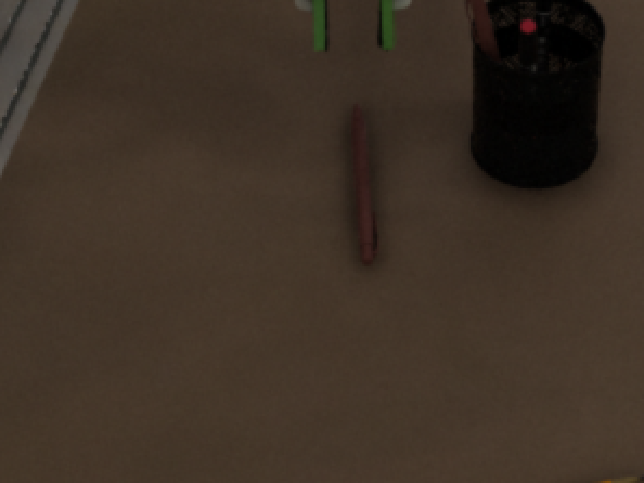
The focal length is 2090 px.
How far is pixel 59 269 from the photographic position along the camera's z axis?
1.301 m

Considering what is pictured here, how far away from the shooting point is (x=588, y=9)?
1302mm

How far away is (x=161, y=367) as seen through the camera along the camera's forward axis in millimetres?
1242

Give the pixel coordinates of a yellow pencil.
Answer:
(625,481)

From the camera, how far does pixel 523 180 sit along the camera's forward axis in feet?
4.356

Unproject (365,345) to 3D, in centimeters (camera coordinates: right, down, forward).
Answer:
(2.6, 6.2, 124.6)

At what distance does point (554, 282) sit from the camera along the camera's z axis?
127.4 cm

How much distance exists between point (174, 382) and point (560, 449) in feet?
0.757

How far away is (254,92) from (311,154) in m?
0.073

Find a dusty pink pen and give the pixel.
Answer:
(365, 215)

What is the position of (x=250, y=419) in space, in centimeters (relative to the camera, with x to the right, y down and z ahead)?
(-4.2, 10.3, 121.2)

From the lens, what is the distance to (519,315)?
4.124 ft

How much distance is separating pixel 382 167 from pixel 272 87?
109 millimetres

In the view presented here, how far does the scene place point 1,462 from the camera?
1.199 metres

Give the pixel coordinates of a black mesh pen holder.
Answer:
[560,157]

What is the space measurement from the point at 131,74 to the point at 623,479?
18.43 inches

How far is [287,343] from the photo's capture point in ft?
4.103
